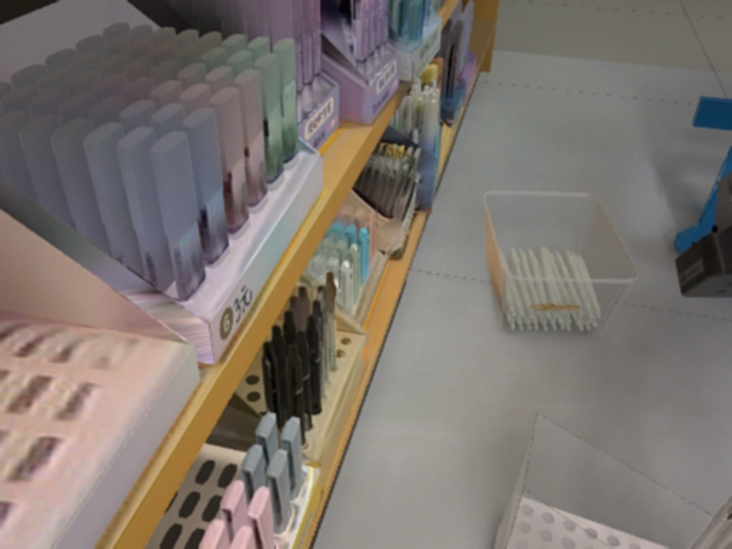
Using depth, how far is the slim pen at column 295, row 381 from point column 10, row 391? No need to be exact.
approximately 21 centimeters
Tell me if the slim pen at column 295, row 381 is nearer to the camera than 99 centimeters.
yes
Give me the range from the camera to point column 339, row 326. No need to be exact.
approximately 61 centimeters
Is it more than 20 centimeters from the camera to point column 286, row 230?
yes
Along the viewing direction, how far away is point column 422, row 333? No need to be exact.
approximately 83 centimeters
